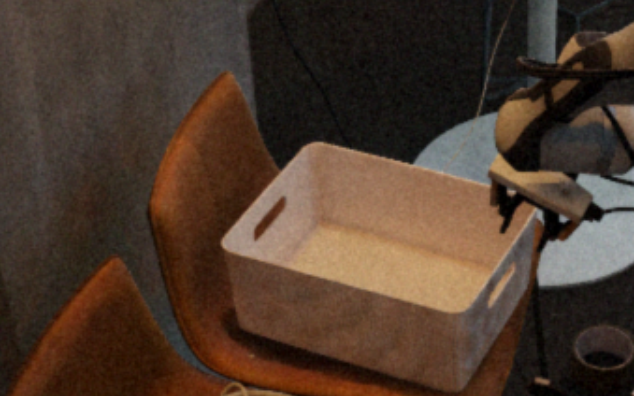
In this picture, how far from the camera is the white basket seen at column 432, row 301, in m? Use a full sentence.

Relative to the camera, the white basket seen at column 432, row 301 sits at a depth of 2.62 m.

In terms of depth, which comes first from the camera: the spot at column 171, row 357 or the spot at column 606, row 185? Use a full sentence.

Between the spot at column 171, row 357 and the spot at column 606, row 185, the one closer to the camera is the spot at column 171, row 357.

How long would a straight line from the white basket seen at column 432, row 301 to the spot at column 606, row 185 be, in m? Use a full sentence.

From the white basket seen at column 432, row 301 to the spot at column 606, row 185 it is 1.34 m.

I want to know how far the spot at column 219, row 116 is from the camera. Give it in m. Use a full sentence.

The scene depth at the spot at column 219, row 116 is 2.61 m.

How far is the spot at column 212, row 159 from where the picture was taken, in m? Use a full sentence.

The distance between the lens and the spot at column 212, row 159 is 2.59 m.

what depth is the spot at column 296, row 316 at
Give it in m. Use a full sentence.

The depth of the spot at column 296, row 316 is 2.50 m.

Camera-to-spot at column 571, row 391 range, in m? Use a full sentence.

Measured from the camera, the spot at column 571, row 391 is 2.35 m away.

